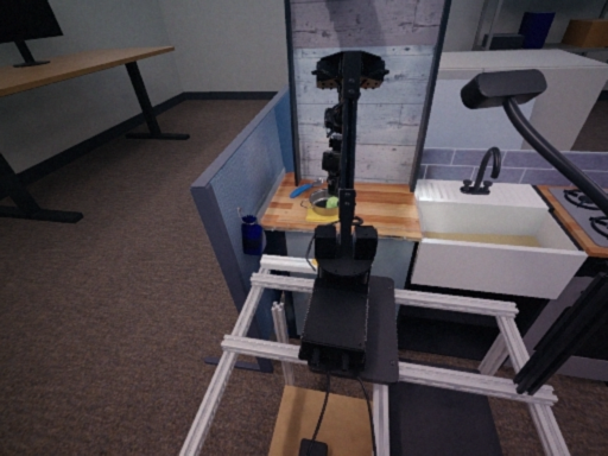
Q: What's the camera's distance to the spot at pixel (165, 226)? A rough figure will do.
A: around 167 cm
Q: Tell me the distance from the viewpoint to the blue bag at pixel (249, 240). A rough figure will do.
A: around 71 cm
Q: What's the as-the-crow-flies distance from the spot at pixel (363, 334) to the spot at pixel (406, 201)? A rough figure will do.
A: around 49 cm
